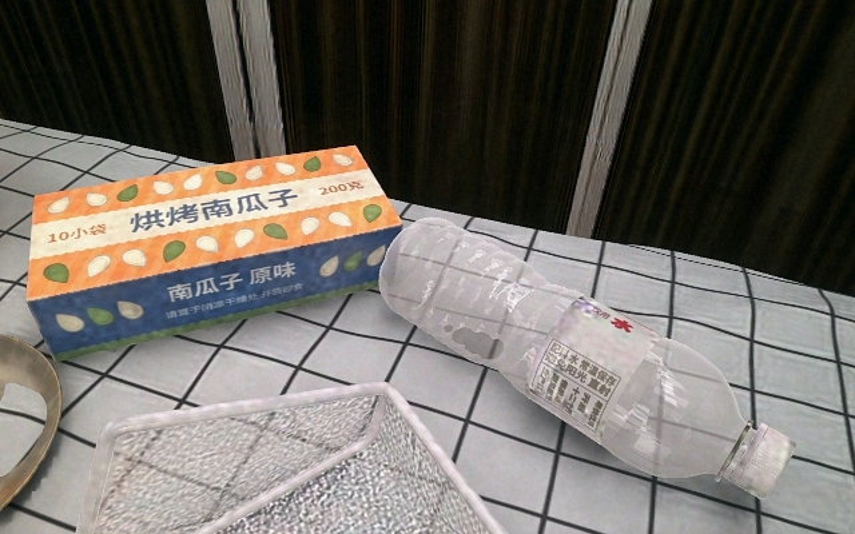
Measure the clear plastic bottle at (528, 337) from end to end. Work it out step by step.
Actual size ~ 19.3 cm
Opposite edges: (383, 261), (745, 451)
Size in the image = sqrt((745 - 383)**2 + (451 - 261)**2) = 409 px
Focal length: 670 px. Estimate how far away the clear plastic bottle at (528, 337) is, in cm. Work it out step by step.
Distance = focal length * actual size / size in the image = 670 * 19.3 / 409 = 31.6 cm
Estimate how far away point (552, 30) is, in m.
0.864
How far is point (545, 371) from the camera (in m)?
0.312
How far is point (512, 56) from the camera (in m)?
0.862
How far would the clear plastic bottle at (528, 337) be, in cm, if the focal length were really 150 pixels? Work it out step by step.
Distance = focal length * actual size / size in the image = 150 * 19.3 / 409 = 7.1 cm
